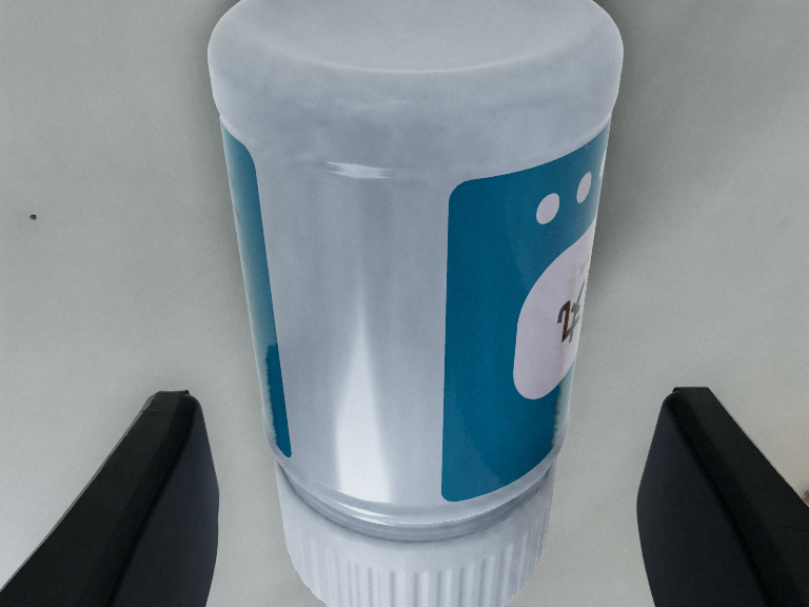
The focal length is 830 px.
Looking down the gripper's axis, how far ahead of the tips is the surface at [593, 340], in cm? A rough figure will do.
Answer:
3 centimetres
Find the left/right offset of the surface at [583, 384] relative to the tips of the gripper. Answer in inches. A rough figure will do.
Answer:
Right by 1 inch
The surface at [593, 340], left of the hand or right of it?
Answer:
Right
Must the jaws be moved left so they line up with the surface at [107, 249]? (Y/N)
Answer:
Y
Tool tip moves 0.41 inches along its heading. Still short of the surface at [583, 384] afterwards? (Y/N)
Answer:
Y
